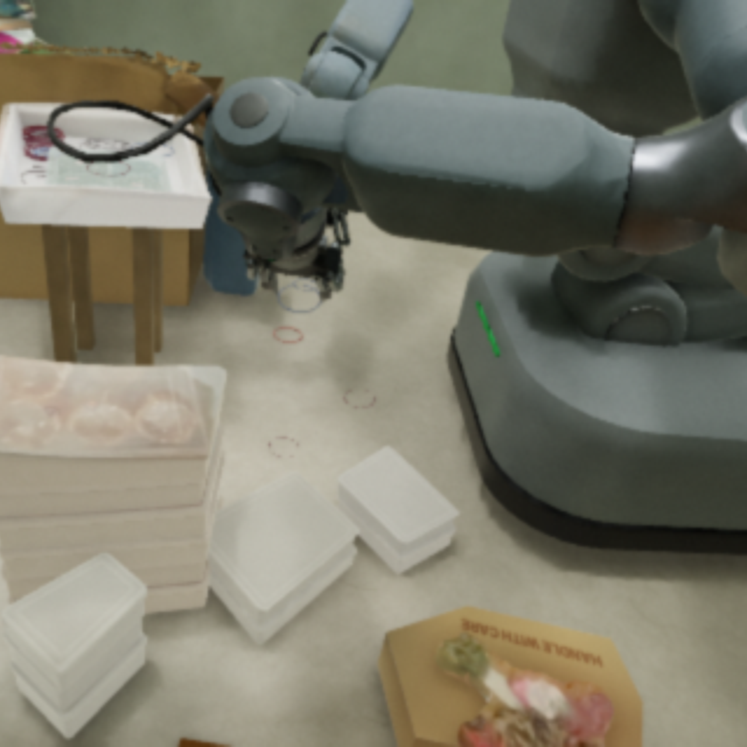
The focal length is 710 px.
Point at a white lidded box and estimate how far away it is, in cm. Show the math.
Pixel: (288, 547)
Edges: (219, 595), (327, 499)
Apparent size = √((327 - 219)² + (595 - 499)²) = 144 px
Real size ≈ 17.6 cm
Distance from the camera = focal length × real size / apparent size = 710 × 17.6 / 144 = 86.8 cm
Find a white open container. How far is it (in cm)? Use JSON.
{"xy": [59, 206], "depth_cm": 84.1}
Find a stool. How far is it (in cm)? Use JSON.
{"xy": [52, 236], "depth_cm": 94.0}
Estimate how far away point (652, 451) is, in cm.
89.0
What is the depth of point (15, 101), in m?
1.09
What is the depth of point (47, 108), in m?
1.07
